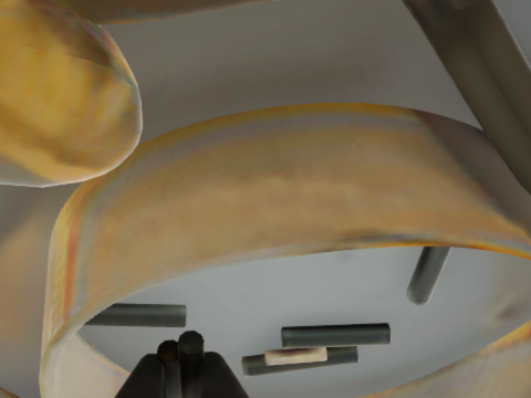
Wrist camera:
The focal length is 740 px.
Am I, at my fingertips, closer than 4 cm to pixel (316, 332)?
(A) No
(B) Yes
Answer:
(B)
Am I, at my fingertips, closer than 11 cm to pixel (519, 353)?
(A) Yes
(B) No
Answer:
(A)
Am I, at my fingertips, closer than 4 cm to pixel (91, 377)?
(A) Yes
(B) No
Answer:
(A)
